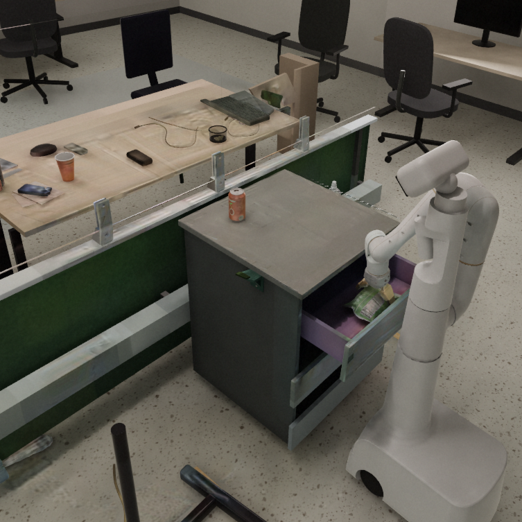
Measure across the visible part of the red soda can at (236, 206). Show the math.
Real size ≈ 13.0 cm
Edge pixels: (236, 187), (236, 220)
Size in the image = 220 − 187 = 33 px
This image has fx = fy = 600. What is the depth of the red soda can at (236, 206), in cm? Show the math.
Depth = focal length × real size / size in the image = 600 × 13.0 / 33 = 236.4 cm
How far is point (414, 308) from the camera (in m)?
1.962
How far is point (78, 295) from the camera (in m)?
2.308
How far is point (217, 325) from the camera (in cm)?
244.6
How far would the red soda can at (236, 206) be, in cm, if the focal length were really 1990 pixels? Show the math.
Depth = focal length × real size / size in the image = 1990 × 13.0 / 33 = 783.9 cm
